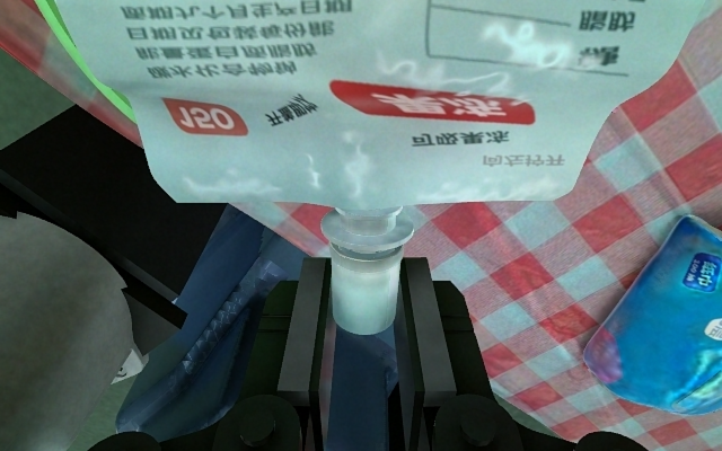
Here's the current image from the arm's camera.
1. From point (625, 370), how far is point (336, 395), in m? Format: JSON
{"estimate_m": 0.269}
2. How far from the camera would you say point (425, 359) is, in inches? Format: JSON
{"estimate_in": 3.0}
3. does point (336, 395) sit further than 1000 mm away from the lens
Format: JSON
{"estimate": false}
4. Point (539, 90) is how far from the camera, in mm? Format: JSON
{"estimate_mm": 62}
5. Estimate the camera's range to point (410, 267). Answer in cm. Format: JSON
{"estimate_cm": 9.6}
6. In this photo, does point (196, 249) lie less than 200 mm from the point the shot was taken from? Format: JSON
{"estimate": false}
